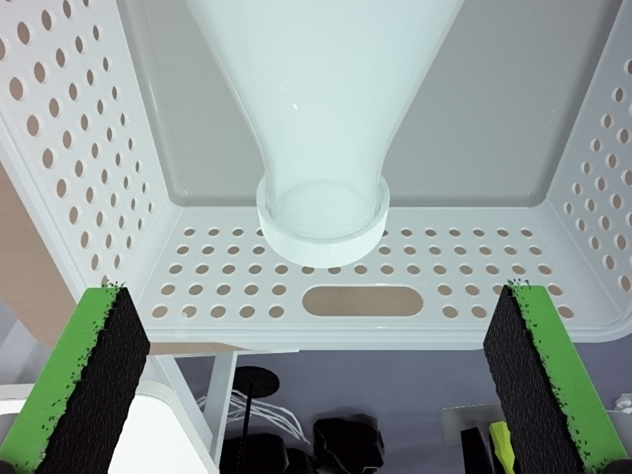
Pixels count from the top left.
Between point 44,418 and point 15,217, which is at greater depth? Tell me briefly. Comparing how far point 44,418 and point 15,217 are from the camera, the farther is point 15,217.
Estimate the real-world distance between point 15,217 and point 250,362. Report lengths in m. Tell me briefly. The 3D distance between point 15,217 and point 250,362 comes to 1.717 meters.
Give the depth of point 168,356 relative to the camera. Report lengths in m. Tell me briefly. The depth of point 168,356 is 1.181 meters.
